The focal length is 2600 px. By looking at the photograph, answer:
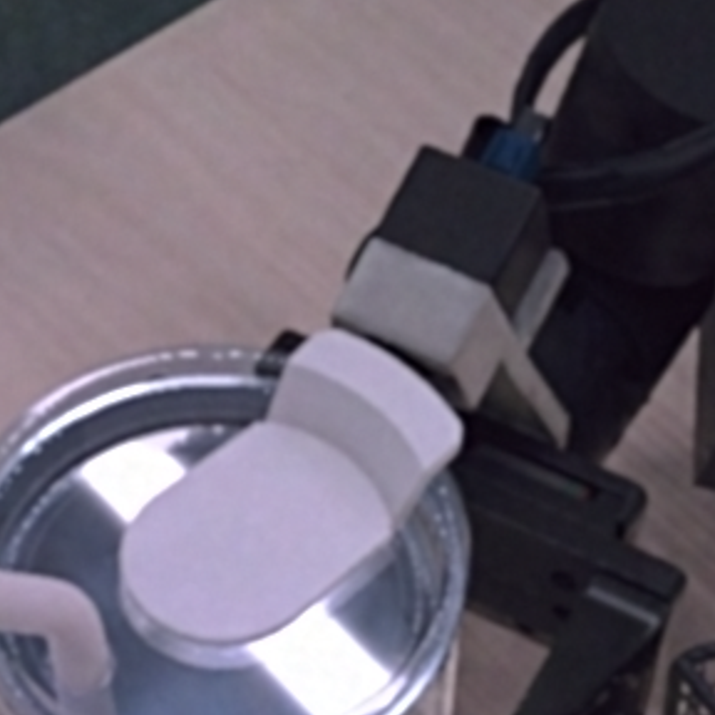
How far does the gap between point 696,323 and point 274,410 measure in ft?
0.64

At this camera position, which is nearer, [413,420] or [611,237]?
[413,420]

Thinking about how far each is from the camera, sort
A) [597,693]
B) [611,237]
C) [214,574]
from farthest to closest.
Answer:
[611,237], [597,693], [214,574]

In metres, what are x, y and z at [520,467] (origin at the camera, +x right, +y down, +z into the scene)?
(0.038, 0.026, 0.610)

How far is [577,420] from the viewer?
2.101 ft

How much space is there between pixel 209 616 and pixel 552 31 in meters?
0.22

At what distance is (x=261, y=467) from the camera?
52.5 cm

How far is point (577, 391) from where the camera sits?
2.108 ft

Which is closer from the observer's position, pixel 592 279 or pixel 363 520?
pixel 363 520

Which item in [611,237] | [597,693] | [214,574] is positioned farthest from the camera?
[611,237]

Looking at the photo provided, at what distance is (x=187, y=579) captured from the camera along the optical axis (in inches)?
19.97

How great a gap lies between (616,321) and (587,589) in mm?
97

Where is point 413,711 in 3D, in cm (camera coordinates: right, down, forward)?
(1.1, 6.8, 49.7)

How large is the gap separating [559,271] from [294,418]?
81mm

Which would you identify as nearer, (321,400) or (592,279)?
(321,400)

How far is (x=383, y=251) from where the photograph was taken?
553 mm

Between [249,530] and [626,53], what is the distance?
0.17 m

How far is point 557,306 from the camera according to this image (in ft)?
2.19

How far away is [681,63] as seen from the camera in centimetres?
61.4

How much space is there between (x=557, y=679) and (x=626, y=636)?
1.8cm

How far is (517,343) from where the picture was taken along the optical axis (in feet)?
1.87

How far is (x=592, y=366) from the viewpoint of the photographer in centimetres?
64.8

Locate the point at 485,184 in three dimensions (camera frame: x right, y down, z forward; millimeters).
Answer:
(27, -36, 555)
